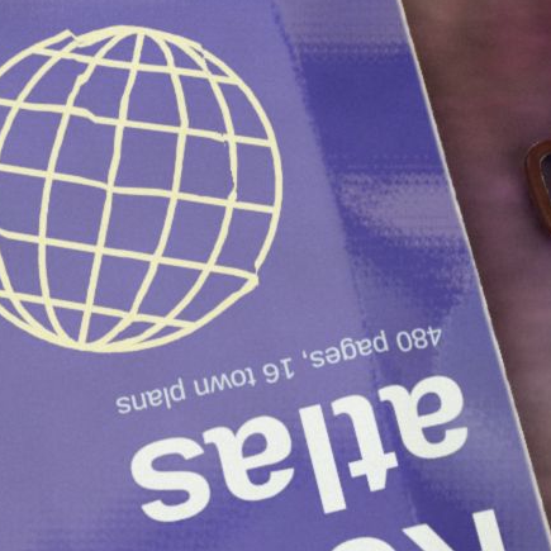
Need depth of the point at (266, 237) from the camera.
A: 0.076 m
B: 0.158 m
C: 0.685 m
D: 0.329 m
D
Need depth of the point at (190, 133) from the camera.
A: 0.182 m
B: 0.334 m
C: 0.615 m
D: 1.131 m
B
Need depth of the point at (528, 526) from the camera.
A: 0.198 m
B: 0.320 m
B
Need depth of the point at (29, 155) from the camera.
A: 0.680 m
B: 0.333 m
B
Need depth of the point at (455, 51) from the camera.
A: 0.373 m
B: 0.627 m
A
